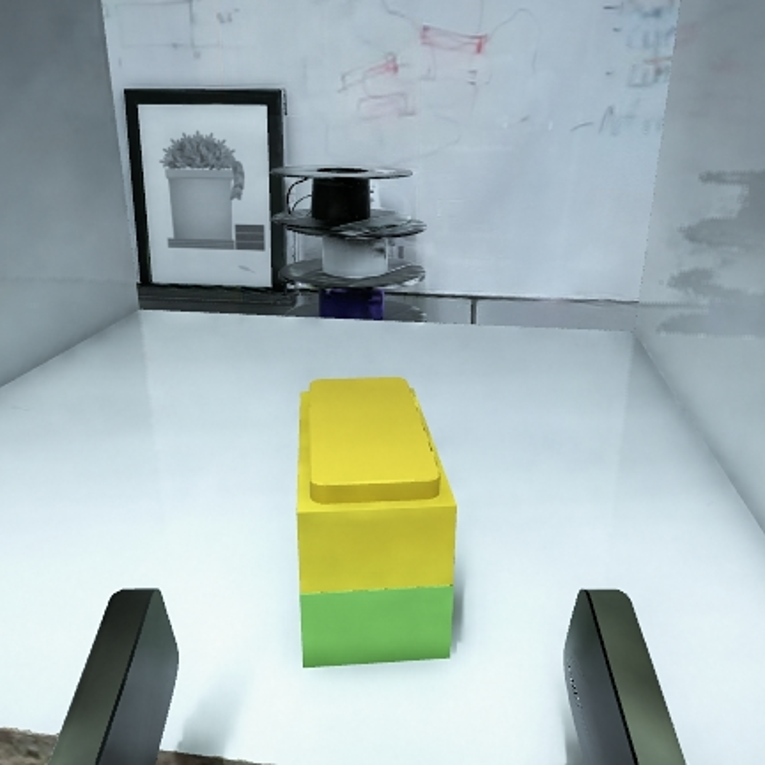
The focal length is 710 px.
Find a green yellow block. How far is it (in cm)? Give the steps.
Location: (399, 617)
Edges: (301, 630), (451, 622)
Apparent size = sqrt((451 - 301)^2 + (630 - 622)^2) = 150 px
Real size: about 3.2 cm
Distance = focal length * real size / apparent size = 710 * 3.2 / 150 = 15.1 cm
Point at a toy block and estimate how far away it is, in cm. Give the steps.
Location: (385, 528)
Edges: (297, 487), (448, 480)
Apparent size = sqrt((448 - 297)^2 + (487 - 480)^2) = 151 px
Real size: about 3.2 cm
Distance = focal length * real size / apparent size = 710 * 3.2 / 151 = 15.0 cm
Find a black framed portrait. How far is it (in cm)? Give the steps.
Location: (186, 188)
Edges: (203, 88), (208, 290)
Apparent size = sqrt((208 - 203)^2 + (290 - 88)^2) = 202 px
Real size: about 32.7 cm
Distance = focal length * real size / apparent size = 710 * 32.7 / 202 = 114.9 cm
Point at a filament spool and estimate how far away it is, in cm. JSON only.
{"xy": [326, 211], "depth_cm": 97.9}
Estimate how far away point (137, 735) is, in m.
0.100
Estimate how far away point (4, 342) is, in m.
0.307
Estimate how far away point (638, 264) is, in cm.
115.8
